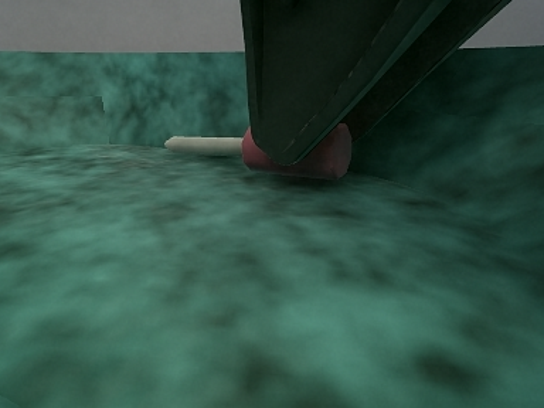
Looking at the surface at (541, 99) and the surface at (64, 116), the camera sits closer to the surface at (541, 99).
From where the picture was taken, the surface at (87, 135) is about 5.2 inches away.
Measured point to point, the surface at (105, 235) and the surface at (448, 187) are 3.2 inches apart.
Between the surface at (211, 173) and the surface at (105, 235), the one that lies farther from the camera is the surface at (211, 173).
